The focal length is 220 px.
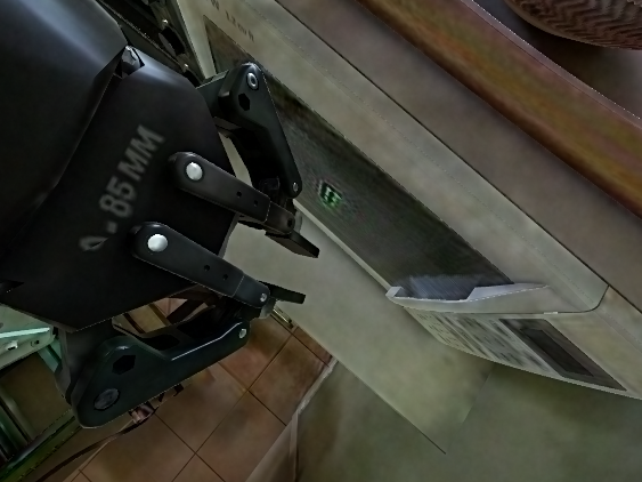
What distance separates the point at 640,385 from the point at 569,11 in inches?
9.75

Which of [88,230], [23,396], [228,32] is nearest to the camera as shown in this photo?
[88,230]

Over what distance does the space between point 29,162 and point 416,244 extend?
23.9 centimetres

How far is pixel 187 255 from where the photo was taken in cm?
7.6

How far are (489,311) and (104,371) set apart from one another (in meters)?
0.256

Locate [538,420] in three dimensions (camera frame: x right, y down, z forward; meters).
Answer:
(0.305, 0.253, 0.292)

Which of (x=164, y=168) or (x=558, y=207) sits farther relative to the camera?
(x=558, y=207)

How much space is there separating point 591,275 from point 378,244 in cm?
17.9

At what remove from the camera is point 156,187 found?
0.072m

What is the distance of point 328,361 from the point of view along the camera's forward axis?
48.26 inches

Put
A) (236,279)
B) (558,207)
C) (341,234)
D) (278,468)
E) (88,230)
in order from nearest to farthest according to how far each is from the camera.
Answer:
(88,230) → (236,279) → (558,207) → (341,234) → (278,468)

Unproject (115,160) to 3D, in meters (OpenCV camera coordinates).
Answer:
(-0.055, -0.021, 0.063)

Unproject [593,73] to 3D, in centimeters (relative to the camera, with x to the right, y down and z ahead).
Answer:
(22.1, -13.3, 18.5)

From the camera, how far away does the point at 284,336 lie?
1.244 m

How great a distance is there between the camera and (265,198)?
10.2cm

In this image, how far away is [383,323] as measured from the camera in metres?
0.415

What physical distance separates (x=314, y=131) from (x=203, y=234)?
0.168 meters

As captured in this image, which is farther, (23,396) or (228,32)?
(23,396)

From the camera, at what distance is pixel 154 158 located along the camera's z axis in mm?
71

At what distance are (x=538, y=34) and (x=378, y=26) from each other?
0.441 ft

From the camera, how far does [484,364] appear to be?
16.07 inches

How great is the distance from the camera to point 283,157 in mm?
114

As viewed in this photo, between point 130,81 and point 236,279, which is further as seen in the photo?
point 236,279
